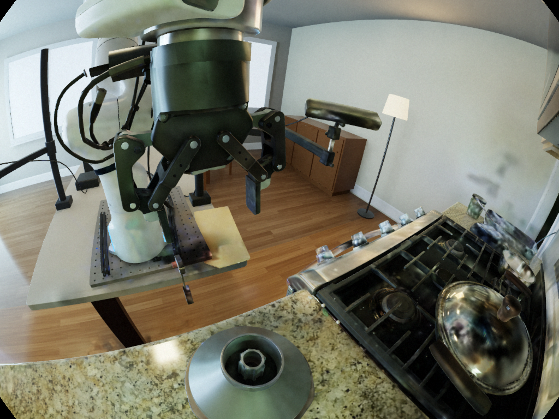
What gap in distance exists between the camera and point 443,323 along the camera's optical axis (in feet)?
0.94

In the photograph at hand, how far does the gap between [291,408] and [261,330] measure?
96mm

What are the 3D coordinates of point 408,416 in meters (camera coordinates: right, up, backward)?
(0.205, -0.329, -0.222)

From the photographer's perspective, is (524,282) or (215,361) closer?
(215,361)

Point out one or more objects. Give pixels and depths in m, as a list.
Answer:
- tray [513, 238]: 0.686 m
- large pan [451, 371]: 0.184 m
- flat yellow sheet [231, 241]: 0.653 m
- stove cooktop [394, 363]: 0.298 m
- pan lid [498, 334]: 0.218 m

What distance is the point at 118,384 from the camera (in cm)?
21.8

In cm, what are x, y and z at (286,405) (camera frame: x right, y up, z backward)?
(0.6, -17.7, -15.7)

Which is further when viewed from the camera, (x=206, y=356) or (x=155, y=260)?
(x=155, y=260)

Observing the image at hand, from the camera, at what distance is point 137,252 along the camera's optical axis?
490 mm

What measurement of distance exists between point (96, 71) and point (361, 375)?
528mm

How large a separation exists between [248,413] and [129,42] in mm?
658

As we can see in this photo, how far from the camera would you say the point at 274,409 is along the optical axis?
150mm

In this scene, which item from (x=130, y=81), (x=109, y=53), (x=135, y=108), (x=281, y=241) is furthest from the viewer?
(x=281, y=241)

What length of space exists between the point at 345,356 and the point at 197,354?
0.851ft

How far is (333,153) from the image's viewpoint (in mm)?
519

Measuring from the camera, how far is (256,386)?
147 mm

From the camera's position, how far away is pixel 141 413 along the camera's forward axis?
0.631 feet

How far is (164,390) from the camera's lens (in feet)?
0.78
